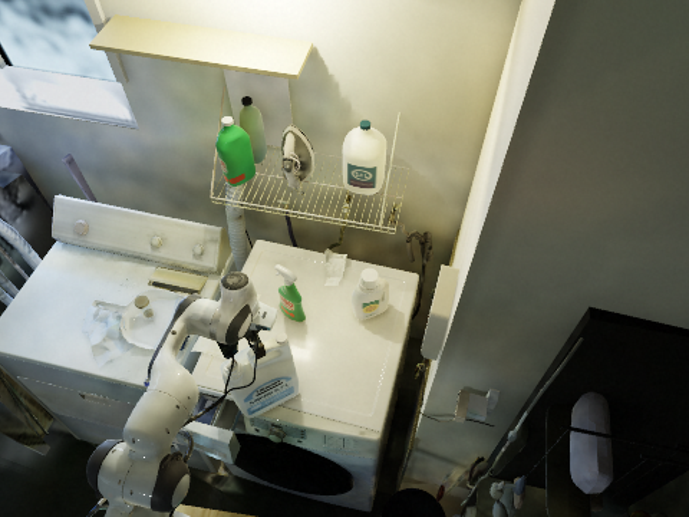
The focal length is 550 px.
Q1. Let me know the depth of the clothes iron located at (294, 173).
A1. It's roughly 6.5 ft from the lens.

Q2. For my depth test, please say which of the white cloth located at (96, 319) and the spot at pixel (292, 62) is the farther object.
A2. The white cloth located at (96, 319), it's more distant.

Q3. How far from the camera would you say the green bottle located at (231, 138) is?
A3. Close to 6.2 ft.

